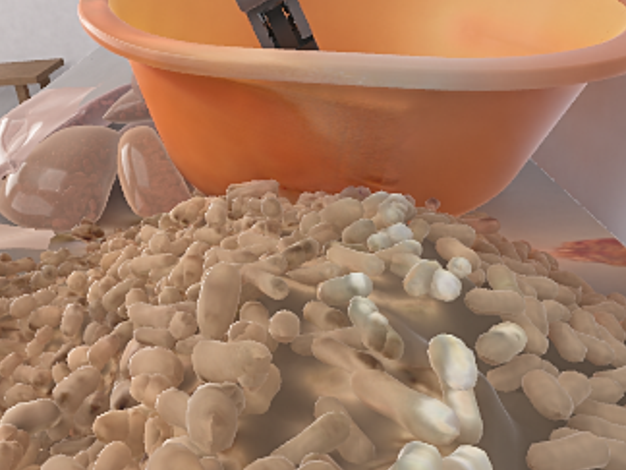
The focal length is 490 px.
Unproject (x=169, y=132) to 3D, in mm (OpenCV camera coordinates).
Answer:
(-141, -99, 442)

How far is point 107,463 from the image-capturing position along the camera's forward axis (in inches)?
6.73

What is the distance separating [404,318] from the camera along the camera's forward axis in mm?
232

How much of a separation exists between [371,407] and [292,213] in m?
0.159

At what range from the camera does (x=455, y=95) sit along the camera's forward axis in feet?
1.117

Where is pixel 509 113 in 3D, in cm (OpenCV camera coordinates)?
(12.3, -8.7, 37.3)

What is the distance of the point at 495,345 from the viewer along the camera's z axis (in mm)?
231

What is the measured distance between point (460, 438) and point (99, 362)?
0.179m

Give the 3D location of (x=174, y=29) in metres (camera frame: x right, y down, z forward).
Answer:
(-0.177, -0.257, 0.570)

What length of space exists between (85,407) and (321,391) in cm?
12.5

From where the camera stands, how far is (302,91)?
0.330 meters

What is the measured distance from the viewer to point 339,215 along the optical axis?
0.291 meters

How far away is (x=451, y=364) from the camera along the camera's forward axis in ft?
0.609

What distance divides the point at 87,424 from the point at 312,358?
125mm

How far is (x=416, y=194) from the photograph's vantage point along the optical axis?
0.416 meters

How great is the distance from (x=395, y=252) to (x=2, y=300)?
0.855 ft

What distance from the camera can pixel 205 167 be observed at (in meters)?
0.433
